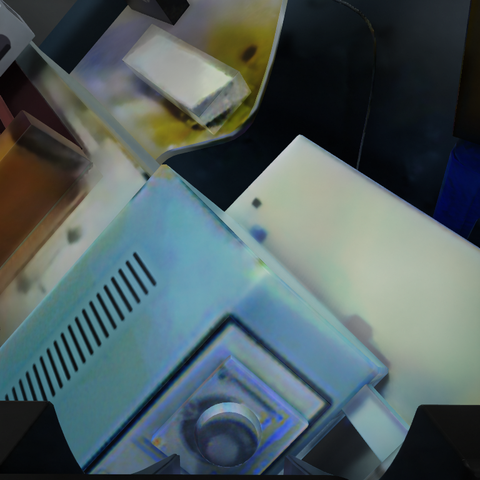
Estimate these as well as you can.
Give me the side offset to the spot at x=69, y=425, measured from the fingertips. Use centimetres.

left by 8.1 centimetres

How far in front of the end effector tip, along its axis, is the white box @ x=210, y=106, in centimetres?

35.9 centimetres

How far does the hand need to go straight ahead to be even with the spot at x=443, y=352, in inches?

2.5 inches

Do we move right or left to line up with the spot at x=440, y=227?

right

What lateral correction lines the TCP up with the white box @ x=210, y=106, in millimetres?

left by 30 millimetres

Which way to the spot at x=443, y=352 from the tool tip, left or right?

right

